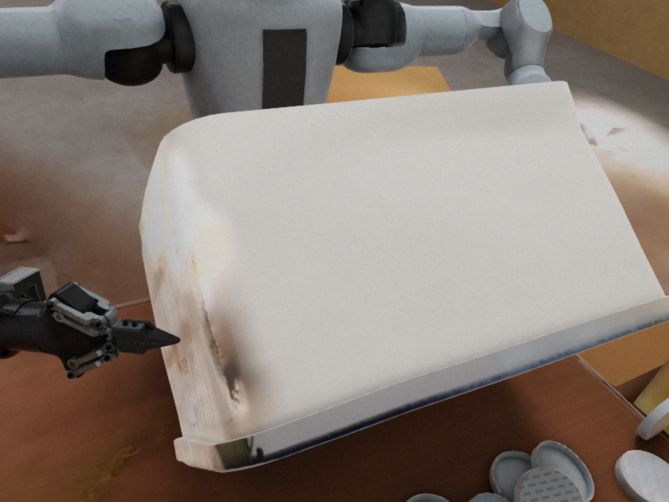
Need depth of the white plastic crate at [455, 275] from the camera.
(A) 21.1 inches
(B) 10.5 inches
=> (A)
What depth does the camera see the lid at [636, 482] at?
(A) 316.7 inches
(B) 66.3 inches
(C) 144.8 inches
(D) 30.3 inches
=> (D)
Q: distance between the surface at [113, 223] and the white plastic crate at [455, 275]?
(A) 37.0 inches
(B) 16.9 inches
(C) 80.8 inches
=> (C)
